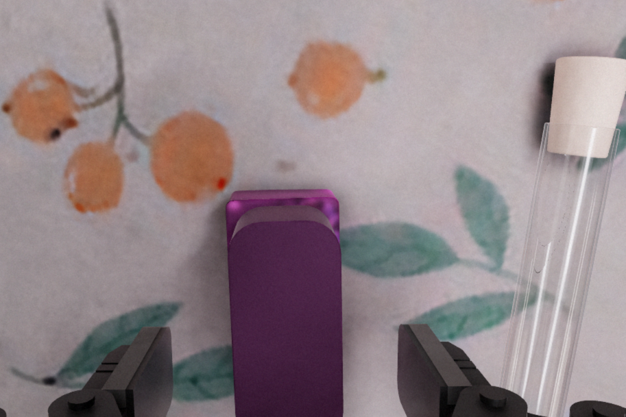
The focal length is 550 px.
To line the gripper up with the clear tube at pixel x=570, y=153, it needs to move 80 millimetres to the right.
The white cap is located 115 millimetres from the end effector's fingertips.
To center the spot at pixel x=297, y=28 on the tool axis, the gripper moves 4 millimetres to the right and 92 millimetres up.
The arm brings its fingertips to the spot at pixel x=428, y=122 by translating the gripper 45 millimetres to the right, 64 millimetres up and 31 millimetres forward.
The scene depth at the clear tube is 154 millimetres.
To point straight at the clear tube, the robot's hand shifts in its camera picture up.
